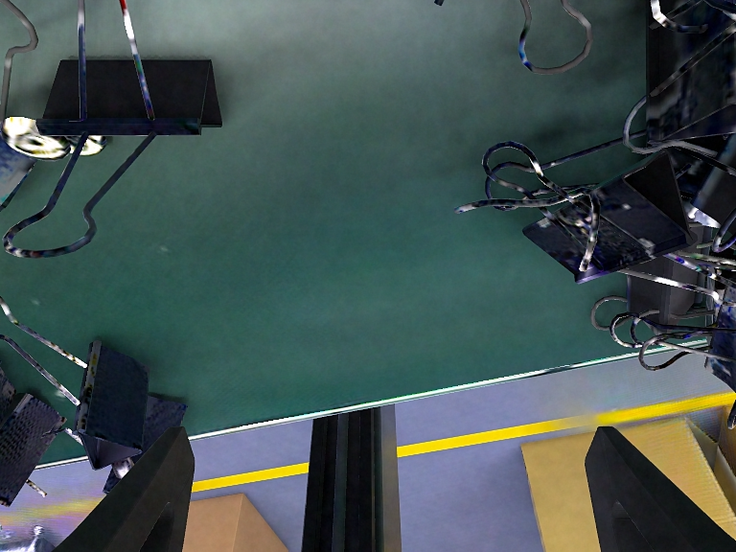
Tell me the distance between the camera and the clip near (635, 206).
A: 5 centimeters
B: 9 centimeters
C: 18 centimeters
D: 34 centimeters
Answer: C: 18 centimeters
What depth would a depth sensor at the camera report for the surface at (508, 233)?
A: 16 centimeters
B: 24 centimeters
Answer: B: 24 centimeters
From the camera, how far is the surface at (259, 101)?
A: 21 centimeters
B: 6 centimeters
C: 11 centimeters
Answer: A: 21 centimeters
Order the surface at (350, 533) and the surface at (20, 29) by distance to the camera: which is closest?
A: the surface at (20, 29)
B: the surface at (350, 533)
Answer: A: the surface at (20, 29)
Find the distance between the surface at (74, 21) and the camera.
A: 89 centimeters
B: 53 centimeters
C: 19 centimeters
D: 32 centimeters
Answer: C: 19 centimeters
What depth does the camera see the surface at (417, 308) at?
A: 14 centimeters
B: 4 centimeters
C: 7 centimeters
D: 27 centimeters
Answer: D: 27 centimeters
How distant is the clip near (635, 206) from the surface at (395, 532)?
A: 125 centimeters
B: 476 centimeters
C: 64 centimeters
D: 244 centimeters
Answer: C: 64 centimeters
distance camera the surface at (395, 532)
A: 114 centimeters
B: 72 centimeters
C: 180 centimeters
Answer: B: 72 centimeters
